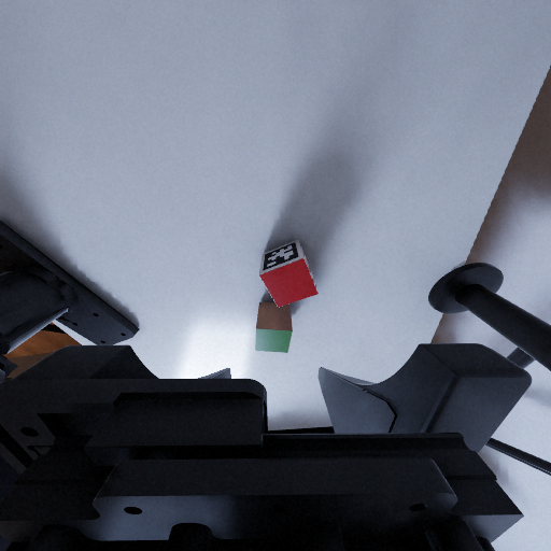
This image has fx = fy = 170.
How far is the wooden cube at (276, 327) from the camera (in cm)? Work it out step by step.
Real size ≈ 3.8 cm
Edges: (256, 326), (292, 328)
Size in pixels = √((292 - 256)² + (328 - 326)²) = 36 px
Depth = focal length · real size / size in pixels = 170 · 3.8 / 36 = 17.9 cm
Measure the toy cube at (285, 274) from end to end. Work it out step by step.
Real size ≈ 5.5 cm
Edges: (275, 248), (296, 301)
Size in pixels = √((296 - 275)² + (301 - 248)²) = 57 px
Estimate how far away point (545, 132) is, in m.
0.190
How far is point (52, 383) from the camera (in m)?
0.036
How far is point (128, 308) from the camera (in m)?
0.220
